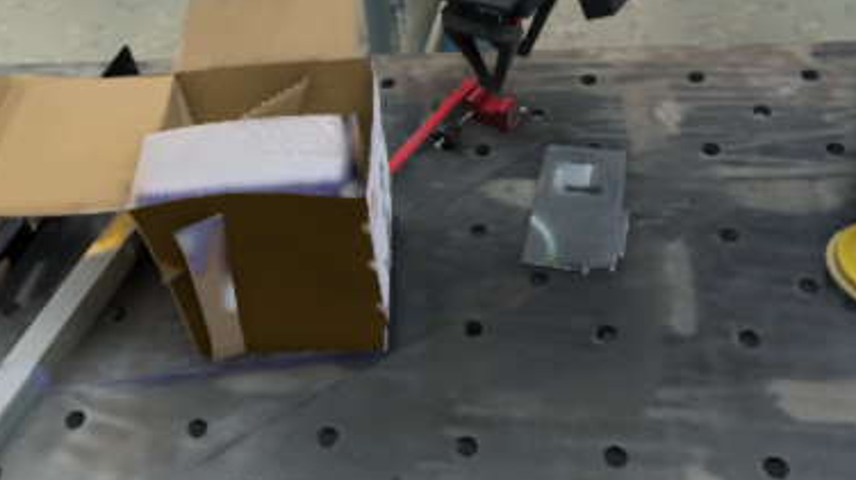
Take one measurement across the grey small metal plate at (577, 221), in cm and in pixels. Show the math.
Real span ≈ 7.7 cm
Edge pixels: (535, 203), (628, 215)
Span in pixels = √((628 − 535)² + (215 − 203)²) = 94 px
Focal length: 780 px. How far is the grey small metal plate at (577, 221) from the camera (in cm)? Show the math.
Depth = focal length × real span / span in pixels = 780 × 7.7 / 94 = 63.9 cm
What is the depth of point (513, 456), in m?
0.535
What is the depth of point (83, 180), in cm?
51.1
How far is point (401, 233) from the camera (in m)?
0.674
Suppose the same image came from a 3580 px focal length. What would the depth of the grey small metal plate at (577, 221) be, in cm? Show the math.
Depth = focal length × real span / span in pixels = 3580 × 7.7 / 94 = 293.3 cm
